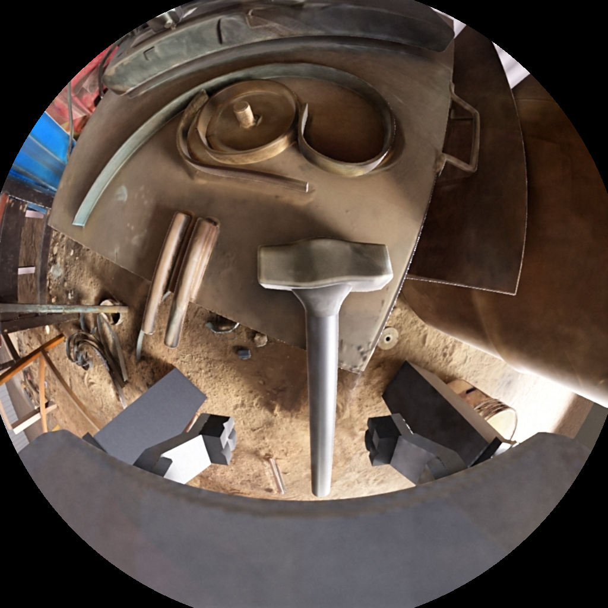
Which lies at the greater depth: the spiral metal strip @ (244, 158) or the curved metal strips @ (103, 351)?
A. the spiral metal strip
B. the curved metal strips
B. the curved metal strips
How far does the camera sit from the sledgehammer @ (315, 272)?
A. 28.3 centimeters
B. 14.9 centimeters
B. 14.9 centimeters
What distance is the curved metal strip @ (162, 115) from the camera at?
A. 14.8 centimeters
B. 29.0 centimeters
A. 14.8 centimeters
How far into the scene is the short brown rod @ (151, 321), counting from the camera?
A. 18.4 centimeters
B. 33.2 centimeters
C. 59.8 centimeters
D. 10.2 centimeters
A. 18.4 centimeters
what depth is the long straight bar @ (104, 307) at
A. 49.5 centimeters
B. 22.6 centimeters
A. 49.5 centimeters
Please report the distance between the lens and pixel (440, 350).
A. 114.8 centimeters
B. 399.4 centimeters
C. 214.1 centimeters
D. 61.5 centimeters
D. 61.5 centimeters
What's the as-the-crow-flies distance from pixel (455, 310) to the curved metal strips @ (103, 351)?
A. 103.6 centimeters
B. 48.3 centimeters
A. 103.6 centimeters
